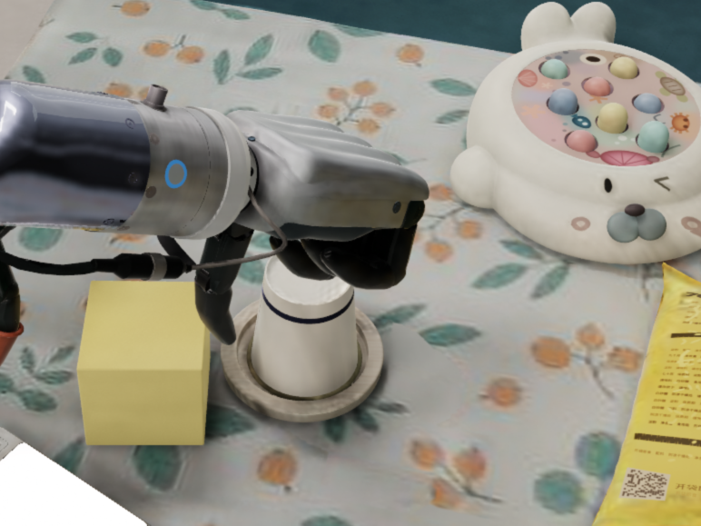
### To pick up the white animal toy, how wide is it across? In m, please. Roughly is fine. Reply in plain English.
0.21 m, roughly.

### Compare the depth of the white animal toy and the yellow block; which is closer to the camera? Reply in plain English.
the yellow block

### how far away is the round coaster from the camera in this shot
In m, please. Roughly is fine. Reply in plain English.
I'd estimate 0.83 m.

